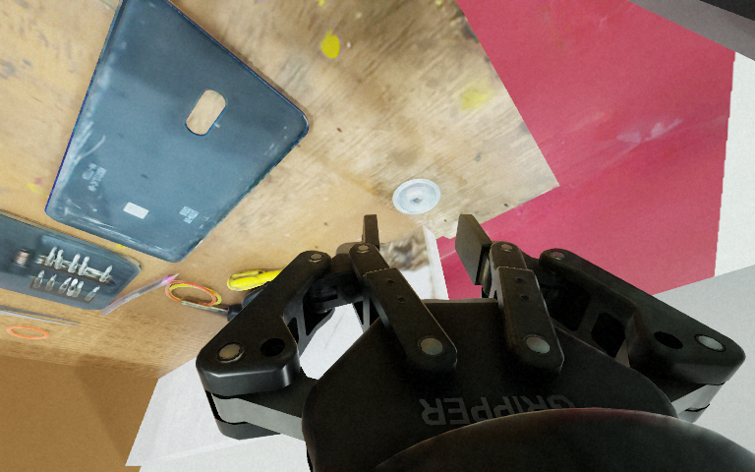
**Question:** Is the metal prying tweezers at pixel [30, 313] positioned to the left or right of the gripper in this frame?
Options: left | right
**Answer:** left

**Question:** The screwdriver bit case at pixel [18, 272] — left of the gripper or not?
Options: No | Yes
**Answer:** Yes

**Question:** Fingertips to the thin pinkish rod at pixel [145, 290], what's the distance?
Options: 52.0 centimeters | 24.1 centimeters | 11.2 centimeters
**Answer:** 24.1 centimeters

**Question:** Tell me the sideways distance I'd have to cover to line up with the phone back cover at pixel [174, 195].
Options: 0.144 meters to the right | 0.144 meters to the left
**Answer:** 0.144 meters to the left

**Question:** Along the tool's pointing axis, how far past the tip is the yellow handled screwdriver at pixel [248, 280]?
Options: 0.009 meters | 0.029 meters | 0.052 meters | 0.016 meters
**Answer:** 0.052 meters

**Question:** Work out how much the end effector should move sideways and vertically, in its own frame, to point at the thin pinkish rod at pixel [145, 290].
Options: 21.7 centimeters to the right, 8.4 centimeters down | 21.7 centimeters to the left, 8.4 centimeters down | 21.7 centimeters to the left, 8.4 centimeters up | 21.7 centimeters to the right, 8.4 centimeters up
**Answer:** 21.7 centimeters to the left, 8.4 centimeters down

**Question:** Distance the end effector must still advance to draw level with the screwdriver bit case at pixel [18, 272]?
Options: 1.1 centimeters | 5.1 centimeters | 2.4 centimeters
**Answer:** 5.1 centimeters

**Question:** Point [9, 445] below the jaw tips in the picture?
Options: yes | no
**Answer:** yes

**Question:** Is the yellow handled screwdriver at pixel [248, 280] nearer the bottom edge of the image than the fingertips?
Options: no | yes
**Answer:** yes

